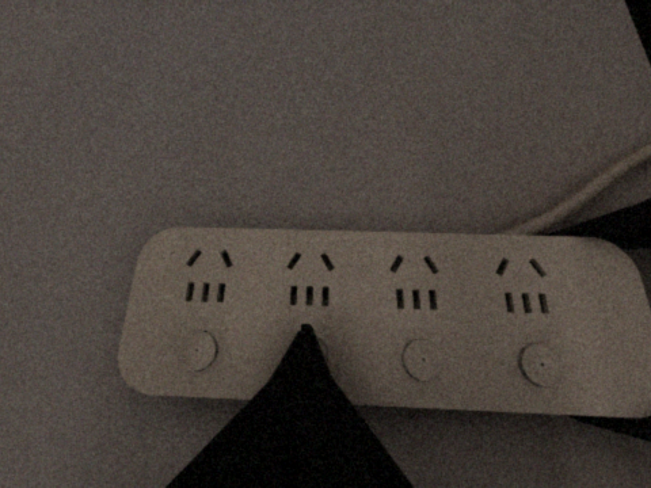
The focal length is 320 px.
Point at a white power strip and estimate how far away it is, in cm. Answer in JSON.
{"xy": [548, 336], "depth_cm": 12.1}
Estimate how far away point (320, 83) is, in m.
0.20
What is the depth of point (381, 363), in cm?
12.0
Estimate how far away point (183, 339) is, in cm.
12.3
